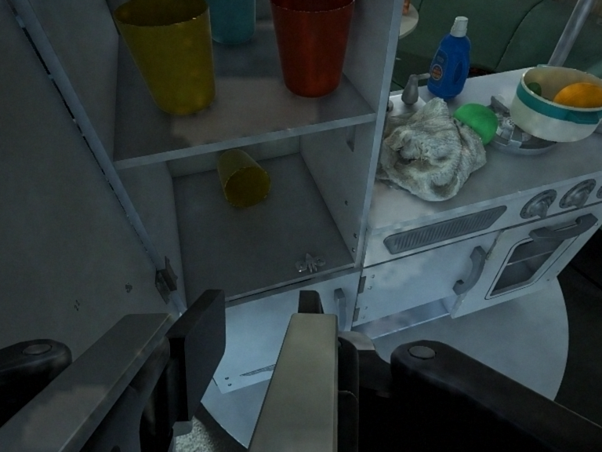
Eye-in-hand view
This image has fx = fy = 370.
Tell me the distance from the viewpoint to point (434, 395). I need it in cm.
6.3 centimetres.
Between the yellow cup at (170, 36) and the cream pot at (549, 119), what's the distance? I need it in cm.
49.8 centimetres.
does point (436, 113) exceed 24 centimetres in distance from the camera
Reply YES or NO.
YES.
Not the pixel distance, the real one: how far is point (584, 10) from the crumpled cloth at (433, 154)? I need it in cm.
43.1 centimetres.
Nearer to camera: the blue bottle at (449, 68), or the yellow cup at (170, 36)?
The yellow cup.
